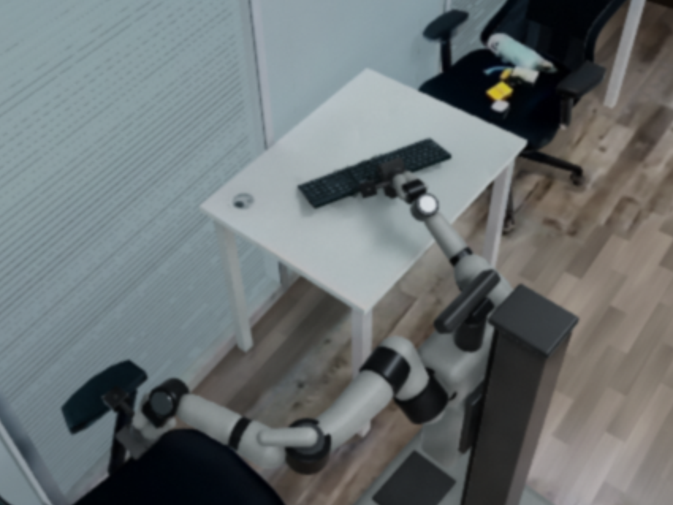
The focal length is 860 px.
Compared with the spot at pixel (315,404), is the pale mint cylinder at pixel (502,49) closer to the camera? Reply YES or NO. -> NO
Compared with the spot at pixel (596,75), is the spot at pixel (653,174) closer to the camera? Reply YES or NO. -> NO
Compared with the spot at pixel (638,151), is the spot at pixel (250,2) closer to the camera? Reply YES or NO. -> YES
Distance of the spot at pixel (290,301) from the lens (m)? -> About 3.20 m
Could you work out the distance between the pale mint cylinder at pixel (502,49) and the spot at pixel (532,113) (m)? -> About 0.34 m
